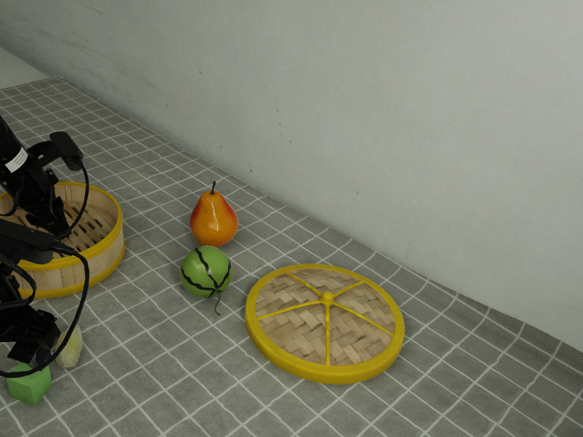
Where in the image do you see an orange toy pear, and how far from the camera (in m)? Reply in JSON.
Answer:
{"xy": [219, 218], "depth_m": 0.889}

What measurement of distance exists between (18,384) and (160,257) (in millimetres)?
309

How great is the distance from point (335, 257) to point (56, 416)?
1.586 feet

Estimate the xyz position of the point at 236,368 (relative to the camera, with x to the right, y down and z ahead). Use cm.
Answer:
(-7.0, 18.8, 71.9)

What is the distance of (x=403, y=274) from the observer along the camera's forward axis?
91.2 cm

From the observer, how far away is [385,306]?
0.82m

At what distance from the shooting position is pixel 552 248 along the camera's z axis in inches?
29.50

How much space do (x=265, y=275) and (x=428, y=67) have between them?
37.4 centimetres

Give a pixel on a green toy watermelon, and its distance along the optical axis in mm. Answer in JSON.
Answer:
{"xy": [201, 277], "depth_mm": 773}

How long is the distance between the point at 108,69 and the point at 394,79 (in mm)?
774

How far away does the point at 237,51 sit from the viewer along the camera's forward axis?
995 mm

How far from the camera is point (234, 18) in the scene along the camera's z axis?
972 millimetres

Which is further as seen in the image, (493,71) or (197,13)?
(197,13)

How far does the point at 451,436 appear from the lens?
2.234 feet

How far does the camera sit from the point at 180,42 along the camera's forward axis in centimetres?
109.2

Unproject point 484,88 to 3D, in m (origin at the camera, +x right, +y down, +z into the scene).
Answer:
(0.235, -0.159, 0.731)

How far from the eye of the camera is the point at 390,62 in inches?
31.64

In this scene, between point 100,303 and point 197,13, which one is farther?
point 197,13

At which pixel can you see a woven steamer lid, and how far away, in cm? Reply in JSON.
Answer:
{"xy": [365, 326], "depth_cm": 77.3}

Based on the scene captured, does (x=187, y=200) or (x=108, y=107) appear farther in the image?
(x=108, y=107)
